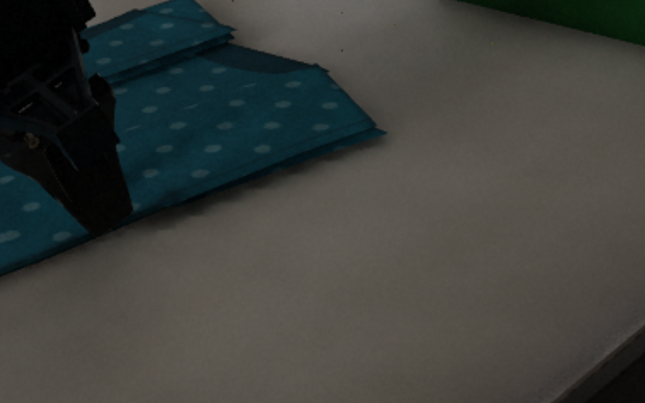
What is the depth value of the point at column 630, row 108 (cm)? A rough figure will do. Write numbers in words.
sixty-six centimetres
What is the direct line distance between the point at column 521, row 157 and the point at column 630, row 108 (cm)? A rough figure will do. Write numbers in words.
eight centimetres
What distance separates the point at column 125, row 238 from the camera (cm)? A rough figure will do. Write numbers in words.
fifty-eight centimetres
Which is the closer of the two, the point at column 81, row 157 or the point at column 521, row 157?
the point at column 81, row 157
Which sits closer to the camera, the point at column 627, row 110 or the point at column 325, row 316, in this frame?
the point at column 325, row 316
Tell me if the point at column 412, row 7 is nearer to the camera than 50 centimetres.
nope
